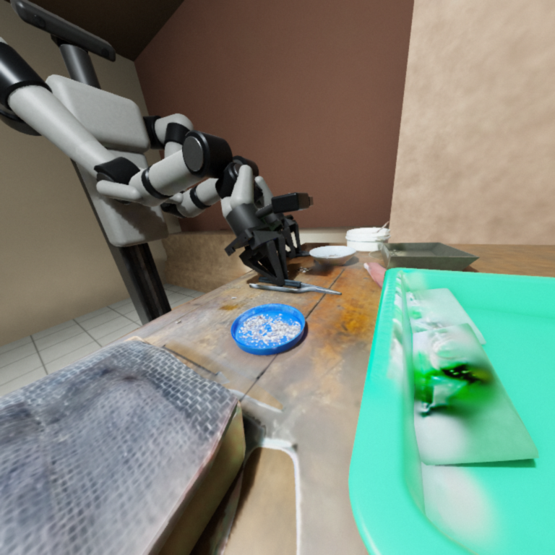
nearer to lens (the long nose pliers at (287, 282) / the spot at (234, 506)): The spot at (234, 506)
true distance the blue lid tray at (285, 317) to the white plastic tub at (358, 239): 0.344 meters
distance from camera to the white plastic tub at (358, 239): 0.472 meters
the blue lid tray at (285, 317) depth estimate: 0.232 meters
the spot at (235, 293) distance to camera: 0.319 meters
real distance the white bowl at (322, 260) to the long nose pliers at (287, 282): 0.114 meters
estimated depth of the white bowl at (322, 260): 0.389 meters
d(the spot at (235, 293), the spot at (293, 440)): 0.233 meters
